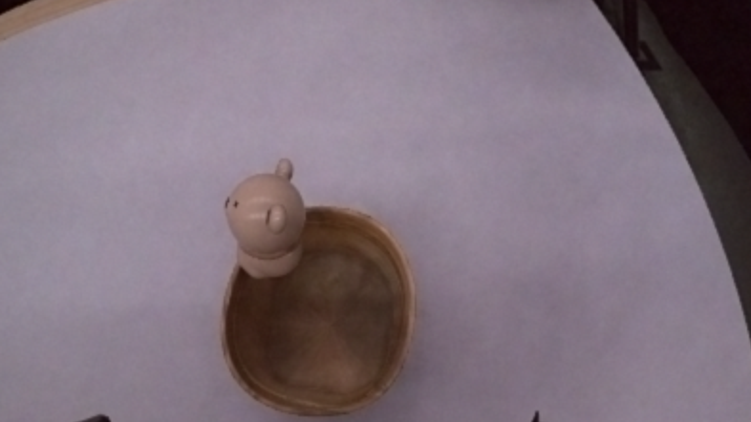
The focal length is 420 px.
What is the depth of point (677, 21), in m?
1.308
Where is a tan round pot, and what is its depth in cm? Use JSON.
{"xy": [339, 352], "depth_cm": 19.5}
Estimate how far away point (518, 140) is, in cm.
26.0
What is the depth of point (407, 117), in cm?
26.6
